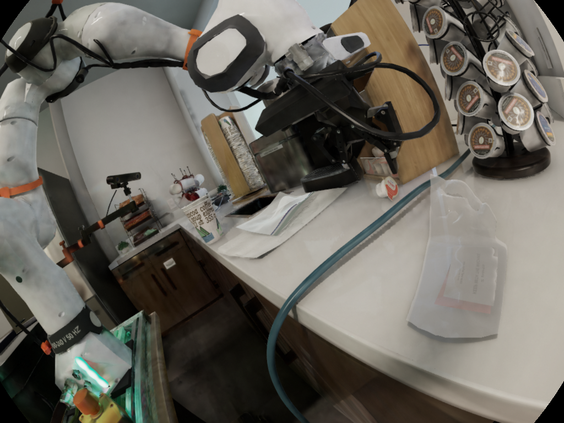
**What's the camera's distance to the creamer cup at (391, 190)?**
0.334 meters, roughly.

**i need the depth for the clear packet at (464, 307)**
Somewhere near 0.102 meters.

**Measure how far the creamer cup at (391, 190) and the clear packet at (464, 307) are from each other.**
Roughly 0.257 meters.

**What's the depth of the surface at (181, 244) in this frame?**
I'd say 1.863 meters.

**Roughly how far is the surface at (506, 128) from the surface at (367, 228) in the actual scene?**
I get 0.237 meters.

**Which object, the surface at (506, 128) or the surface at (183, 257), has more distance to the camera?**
The surface at (183, 257) sits farther back.

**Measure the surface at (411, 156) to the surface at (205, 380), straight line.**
About 1.585 meters.

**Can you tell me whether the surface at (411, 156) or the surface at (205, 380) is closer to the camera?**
The surface at (411, 156) sits closer.

